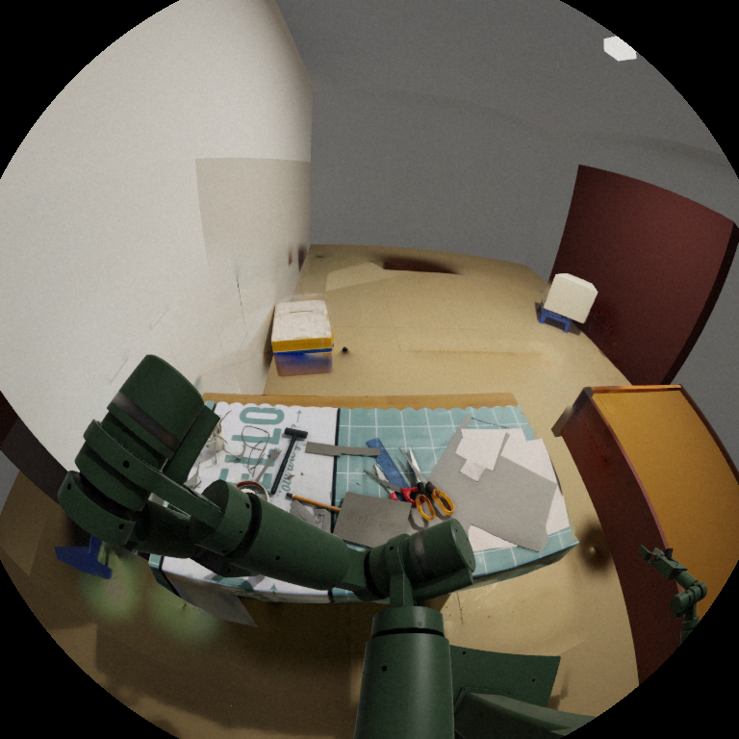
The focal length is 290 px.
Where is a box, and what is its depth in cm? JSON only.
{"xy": [316, 358], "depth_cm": 190.3}
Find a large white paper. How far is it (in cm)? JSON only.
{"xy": [553, 520], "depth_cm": 45.6}
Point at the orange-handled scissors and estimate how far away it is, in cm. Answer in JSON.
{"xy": [430, 488], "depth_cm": 51.0}
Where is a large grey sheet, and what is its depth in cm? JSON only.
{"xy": [518, 491], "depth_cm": 51.5}
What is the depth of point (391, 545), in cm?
27.1
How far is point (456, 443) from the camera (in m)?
0.614
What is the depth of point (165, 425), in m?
0.136
